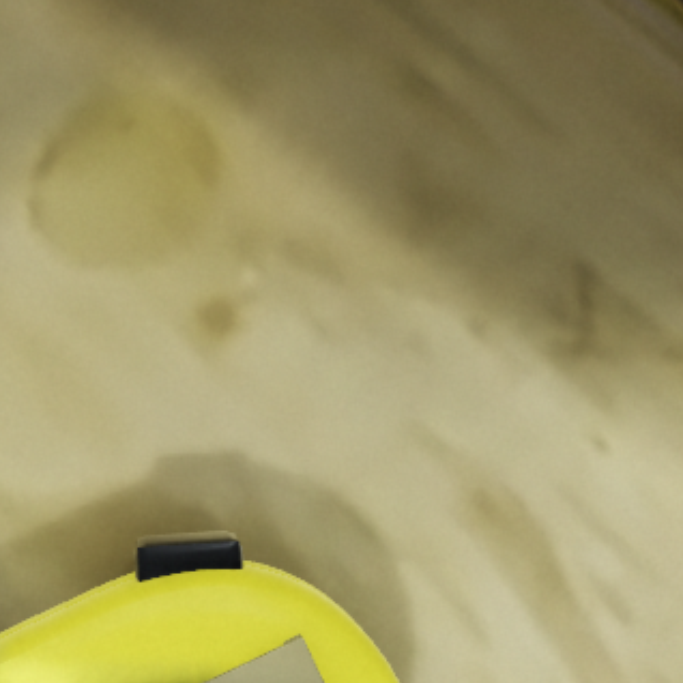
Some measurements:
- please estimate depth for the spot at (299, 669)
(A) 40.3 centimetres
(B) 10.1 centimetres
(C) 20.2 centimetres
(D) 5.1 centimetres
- C
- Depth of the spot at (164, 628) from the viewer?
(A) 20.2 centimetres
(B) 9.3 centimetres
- A
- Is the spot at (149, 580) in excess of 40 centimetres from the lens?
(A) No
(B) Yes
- A
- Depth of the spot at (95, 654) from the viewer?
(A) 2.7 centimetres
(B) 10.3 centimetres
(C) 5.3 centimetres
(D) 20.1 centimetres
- D
